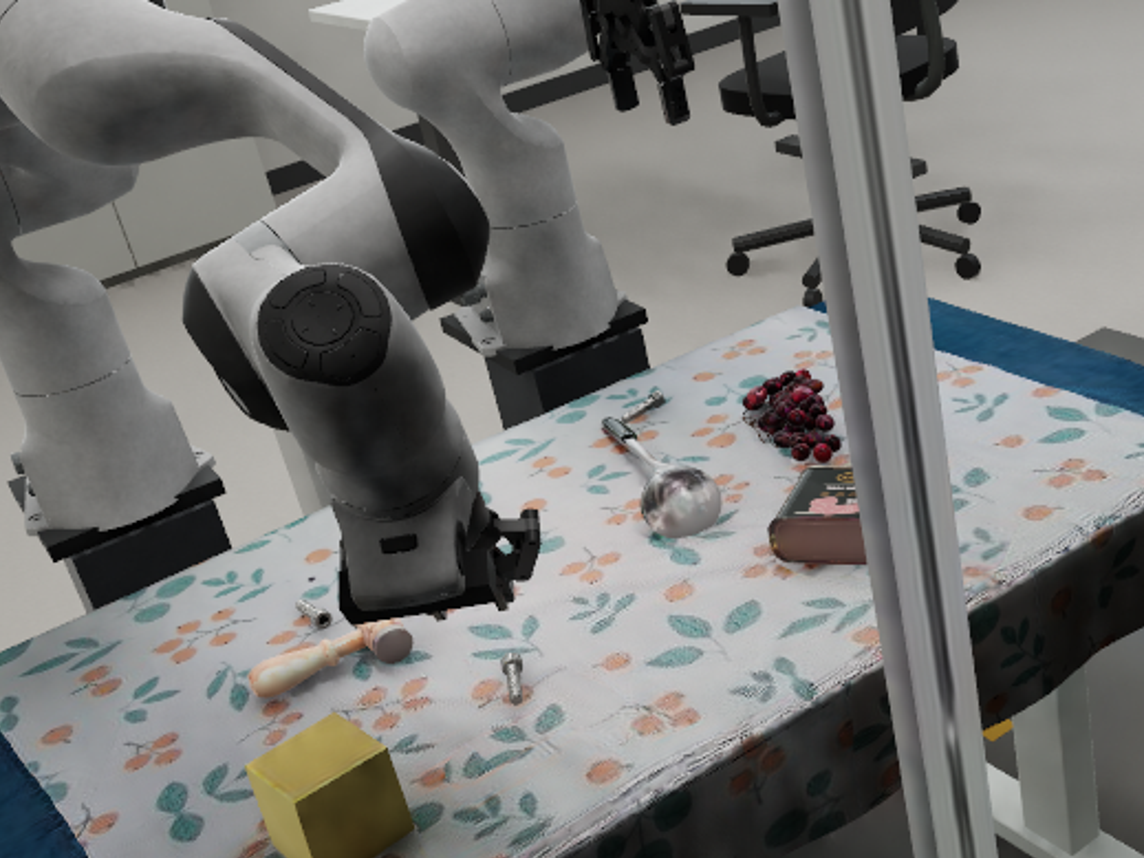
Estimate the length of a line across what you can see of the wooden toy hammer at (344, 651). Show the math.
True span ≈ 12.3 cm
Endpoints: (249, 678), (409, 634)
Span in pixels = sqrt((409 - 249)^2 + (678 - 634)^2) = 166 px
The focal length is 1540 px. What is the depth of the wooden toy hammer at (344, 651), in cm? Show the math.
Distance from the camera = focal length * true span / span in pixels = 1540 * 12.3 / 166 = 114.1 cm
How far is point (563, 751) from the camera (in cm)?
107.2
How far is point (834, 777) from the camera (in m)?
1.12
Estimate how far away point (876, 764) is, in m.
1.14
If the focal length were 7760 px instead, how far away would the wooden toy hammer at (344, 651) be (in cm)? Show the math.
Distance from the camera = focal length * true span / span in pixels = 7760 * 12.3 / 166 = 575.0 cm
